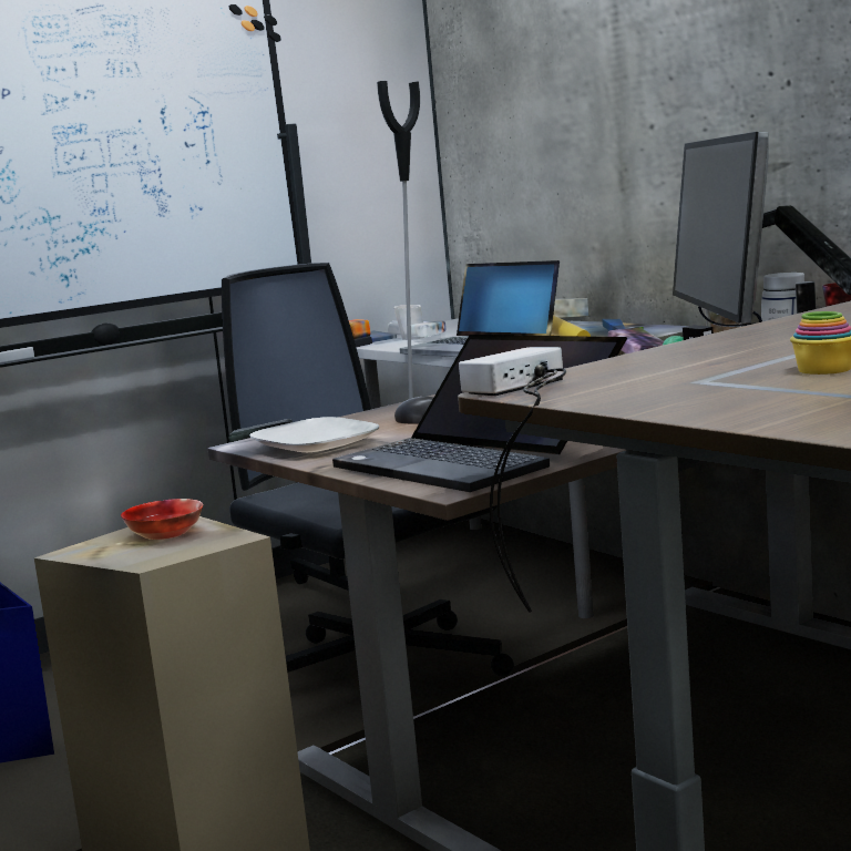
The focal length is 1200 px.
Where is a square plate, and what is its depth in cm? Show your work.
Position in the image: (293, 440)
Endpoints: (260, 442), (378, 425)
Apparent span = √((378 - 260)² + (442 - 425)²) = 119 px
True span ≈ 23.0 cm
Depth = focal length × true span / apparent span = 1200 × 23.0 / 119 = 231.9 cm
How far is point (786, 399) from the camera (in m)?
1.472
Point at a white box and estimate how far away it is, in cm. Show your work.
Position in the image: (546, 366)
Endpoints: (459, 377), (562, 377)
Apparent span = 562 - 459 = 103 px
True span ≈ 15.2 cm
Depth = focal length × true span / apparent span = 1200 × 15.2 / 103 = 177.1 cm
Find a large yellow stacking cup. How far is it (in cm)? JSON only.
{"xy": [824, 359], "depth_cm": 159.4}
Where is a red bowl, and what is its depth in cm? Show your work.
Position in the image: (172, 515)
Endpoints: (126, 525), (200, 514)
Apparent span = √((200 - 126)² + (525 - 514)²) = 75 px
True span ≈ 13.2 cm
Depth = focal length × true span / apparent span = 1200 × 13.2 / 75 = 211.2 cm
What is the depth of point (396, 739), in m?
2.208
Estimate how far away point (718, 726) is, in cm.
256.4
